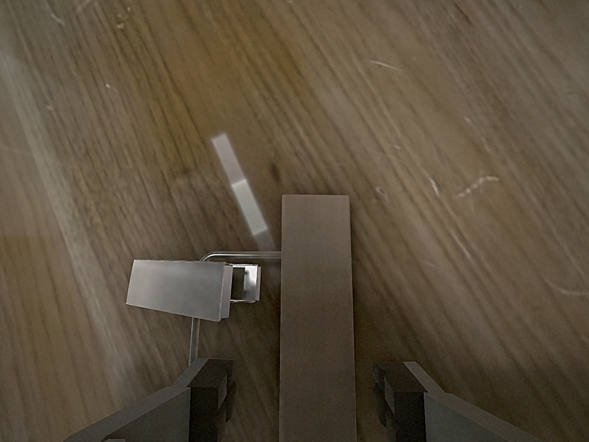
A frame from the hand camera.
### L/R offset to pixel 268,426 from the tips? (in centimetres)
1.5 cm to the left

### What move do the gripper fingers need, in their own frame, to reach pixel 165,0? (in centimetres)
7.2 cm to the left, then 17.8 cm up, then 1.2 cm forward

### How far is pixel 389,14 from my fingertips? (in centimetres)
approx. 17.1 cm

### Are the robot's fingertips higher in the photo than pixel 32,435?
yes

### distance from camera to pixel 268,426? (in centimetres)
approx. 8.6 cm

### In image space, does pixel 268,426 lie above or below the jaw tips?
below

